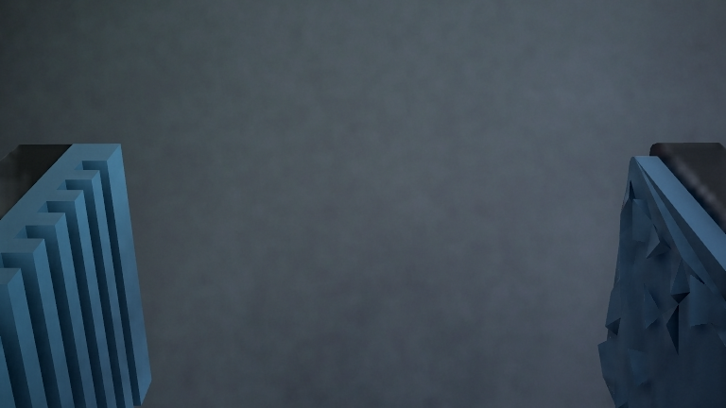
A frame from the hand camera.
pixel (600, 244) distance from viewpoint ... 16 centimeters
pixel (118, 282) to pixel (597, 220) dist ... 11 centimeters
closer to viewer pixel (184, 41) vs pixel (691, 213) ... pixel (691, 213)
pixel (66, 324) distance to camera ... 6 centimeters
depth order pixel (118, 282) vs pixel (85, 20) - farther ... pixel (85, 20)
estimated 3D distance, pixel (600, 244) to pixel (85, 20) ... 11 centimeters
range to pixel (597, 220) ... 16 centimeters
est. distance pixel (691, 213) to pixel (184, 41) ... 13 centimeters
